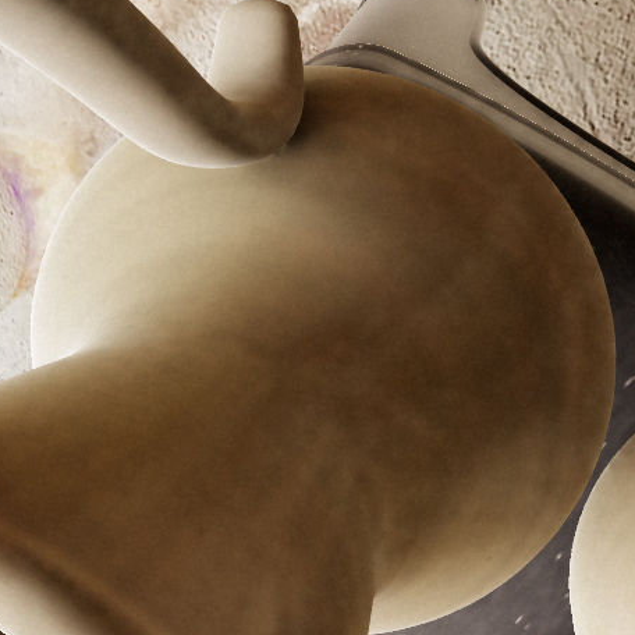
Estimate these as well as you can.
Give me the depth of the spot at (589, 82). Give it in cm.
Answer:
61.0
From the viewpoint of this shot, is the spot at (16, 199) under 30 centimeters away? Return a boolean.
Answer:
false
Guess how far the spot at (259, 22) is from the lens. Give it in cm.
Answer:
22.0
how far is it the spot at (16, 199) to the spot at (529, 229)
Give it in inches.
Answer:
23.5
